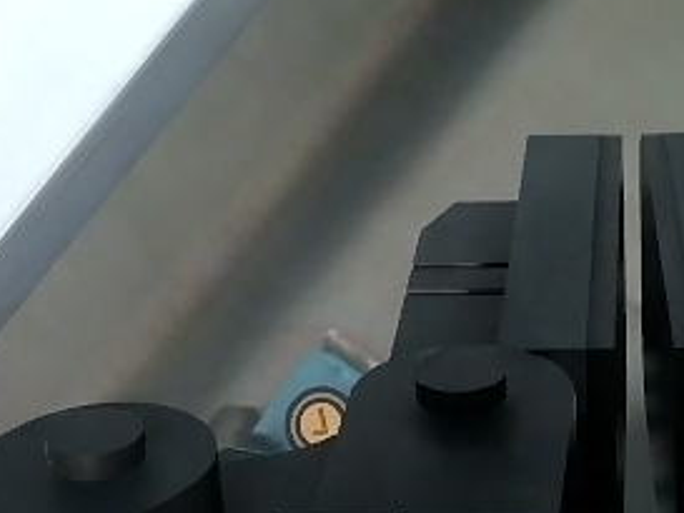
From the lens, the spot at pixel (477,454) is about 11 cm away.
Along the camera's viewing axis, the spot at pixel (201,238) is 116 cm out.
In camera coordinates, the spot at pixel (522,86) has a depth of 113 cm.
Of the spot at pixel (98,441) and the spot at pixel (326,73), the one in front from the camera's view is the spot at pixel (98,441).
The distance between the lens and the spot at pixel (299,504) is 12 cm.
The distance from the camera to the spot at pixel (169,264) comes out to 116 cm.
The vector from the spot at pixel (522,86) to the spot at pixel (98,441) has a length of 102 cm.
